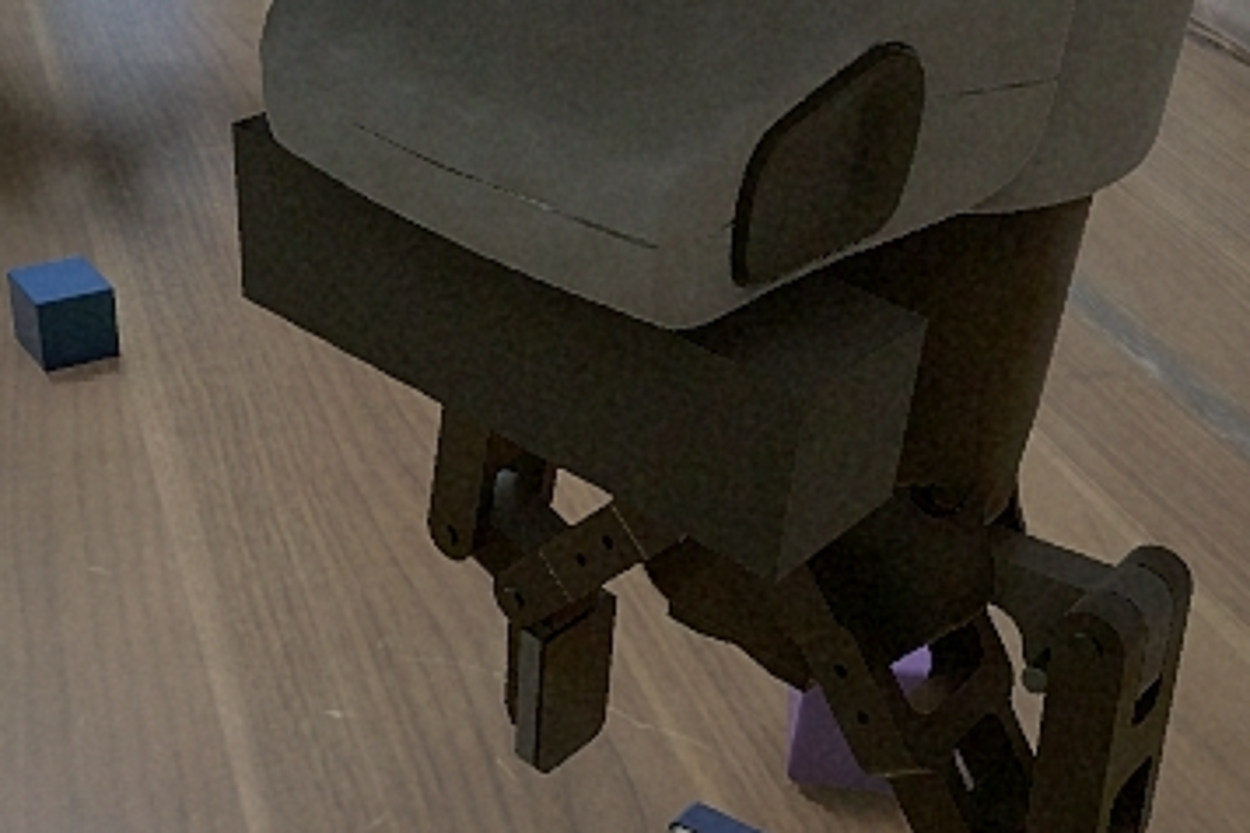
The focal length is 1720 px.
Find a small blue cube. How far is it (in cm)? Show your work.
Position in the image: (85, 327)
Edge pixels: (54, 263), (75, 366)
Span in pixels = sqrt((75 - 54)**2 + (366 - 263)**2) = 105 px
True span ~ 3.4 cm
Distance = focal length * true span / span in pixels = 1720 * 3.4 / 105 = 55.7 cm
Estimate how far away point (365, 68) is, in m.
0.188
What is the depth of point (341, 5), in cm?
19.3
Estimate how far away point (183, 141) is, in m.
0.696
